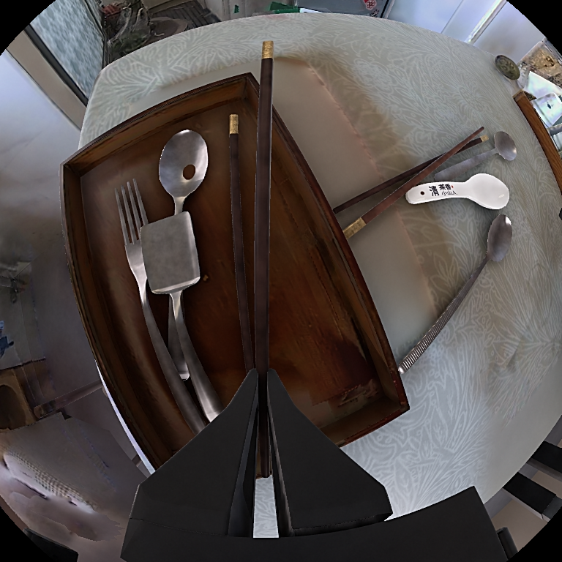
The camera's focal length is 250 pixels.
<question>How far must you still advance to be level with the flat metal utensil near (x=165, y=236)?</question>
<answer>The axial distance from the jaws to the flat metal utensil is 75 mm.</answer>
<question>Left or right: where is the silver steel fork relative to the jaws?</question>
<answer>Relative to my fingers, the silver steel fork is on my left.</answer>
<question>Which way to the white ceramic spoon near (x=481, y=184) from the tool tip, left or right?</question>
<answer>Compared with the jaws, the white ceramic spoon near (x=481, y=184) is off to the right.</answer>
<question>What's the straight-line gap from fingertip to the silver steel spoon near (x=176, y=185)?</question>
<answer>The silver steel spoon near (x=176, y=185) sits 144 mm from the gripper's fingertips.</answer>
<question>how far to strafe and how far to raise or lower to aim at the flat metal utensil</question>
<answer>To center the flat metal utensil on the tool axis, the gripper moves 66 mm to the left and 50 mm up.</answer>
